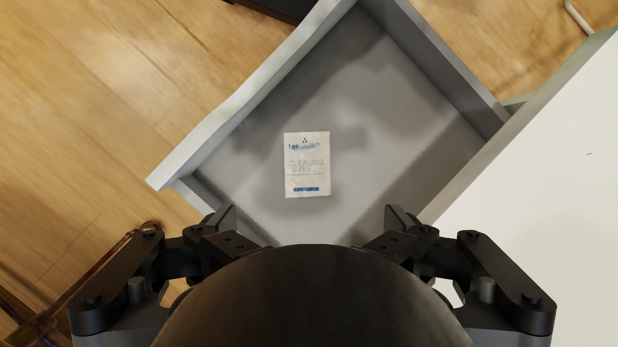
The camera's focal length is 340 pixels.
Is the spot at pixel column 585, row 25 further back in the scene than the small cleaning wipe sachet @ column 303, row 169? Yes.
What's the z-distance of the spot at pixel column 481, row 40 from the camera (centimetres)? 107.7 centimetres.
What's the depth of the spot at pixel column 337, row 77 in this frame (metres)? 0.417 metres.
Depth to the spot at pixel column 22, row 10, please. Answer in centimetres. 90.7 centimetres.
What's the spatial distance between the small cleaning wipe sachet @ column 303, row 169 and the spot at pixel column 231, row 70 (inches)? 26.7 inches.
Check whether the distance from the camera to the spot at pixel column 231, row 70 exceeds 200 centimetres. No.
